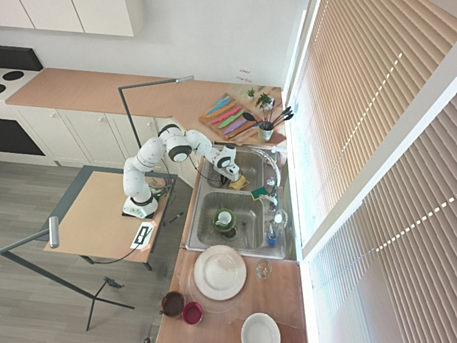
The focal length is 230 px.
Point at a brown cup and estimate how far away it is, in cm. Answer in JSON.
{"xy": [171, 308], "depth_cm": 106.2}
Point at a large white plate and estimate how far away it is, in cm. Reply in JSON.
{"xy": [221, 269], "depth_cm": 118.6}
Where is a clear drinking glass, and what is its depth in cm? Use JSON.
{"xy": [265, 273], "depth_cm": 113.6}
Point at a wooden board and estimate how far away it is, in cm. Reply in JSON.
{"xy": [225, 98], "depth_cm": 212.7}
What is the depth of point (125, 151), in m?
2.409
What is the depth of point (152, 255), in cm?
211.3
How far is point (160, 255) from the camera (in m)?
2.116
